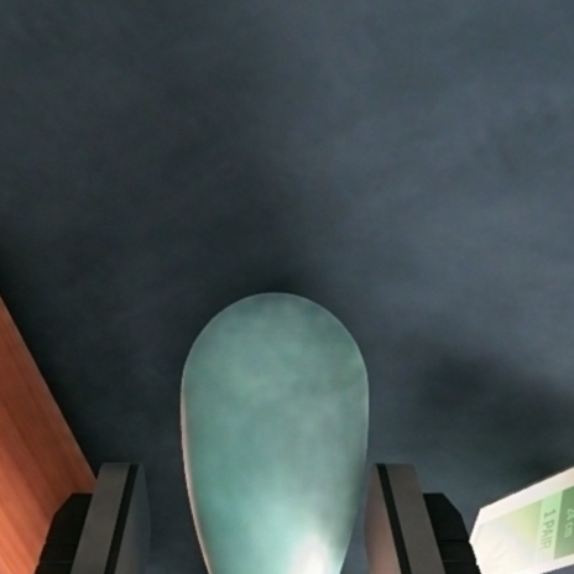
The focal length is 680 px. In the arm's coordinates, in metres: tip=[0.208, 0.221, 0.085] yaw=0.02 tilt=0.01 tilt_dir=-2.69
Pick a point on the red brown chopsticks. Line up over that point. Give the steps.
Red brown chopsticks: at (554, 531)
Going straight down, the gripper lands at: (257, 468)
Error right in the picture ≈ 0.062 m
Error up in the picture ≈ -0.015 m
Picture right, in the arm's axes = (cos(yaw), sin(yaw)) = (cos(0.02), sin(0.02)) = (1.000, 0.020)
Picture up, in the arm's axes = (-sin(yaw), cos(yaw)) = (-0.020, 1.000)
Move = error right × picture right + error up × picture up = 0.062 × (1.000, 0.020) + (-0.015) × (-0.020, 1.000) = (0.062, -0.014) m
New position = tip + move = (0.208, 0.221) + (0.062, -0.014) = (0.270, 0.207) m
Distance to move = √(0.062² + (-0.014)²) = 0.064 m
Lined up to begin with (within 0.02 m)? 0.064 ≥ 0.02, so no
